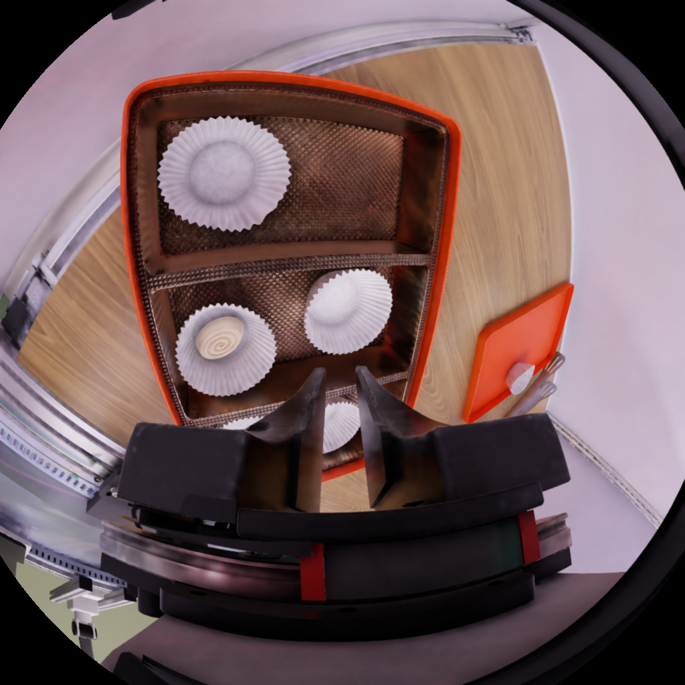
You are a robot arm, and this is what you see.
If I drew a straight line from pixel (453, 447) to the white oval chocolate at pixel (231, 335), how long would it be? -> about 0.182 meters
The white oval chocolate at pixel (231, 335) or the white pleated paper cup at pixel (342, 306): which one is nearer the camera? -> the white oval chocolate
Need the closer of pixel (205, 195) and the orange box at pixel (285, 77) to the camera. -> the orange box at pixel (285, 77)
Depth to pixel (493, 330), please. -> about 0.344 meters
which one is more distant pixel (190, 365) or pixel (453, 447) -> pixel (190, 365)
